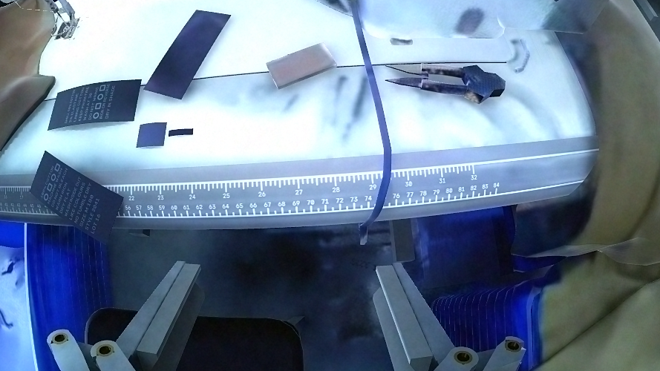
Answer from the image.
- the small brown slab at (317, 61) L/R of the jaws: Right
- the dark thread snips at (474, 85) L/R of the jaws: Right
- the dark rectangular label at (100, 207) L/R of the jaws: Left
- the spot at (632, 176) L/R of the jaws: Right
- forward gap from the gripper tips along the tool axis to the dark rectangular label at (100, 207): 6.4 centimeters
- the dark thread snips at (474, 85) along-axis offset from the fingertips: 9.0 centimeters
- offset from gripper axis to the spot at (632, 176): Right 31.8 centimeters, up 1.9 centimeters
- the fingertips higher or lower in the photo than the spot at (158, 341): Higher
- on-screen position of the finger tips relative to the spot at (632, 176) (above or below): Below
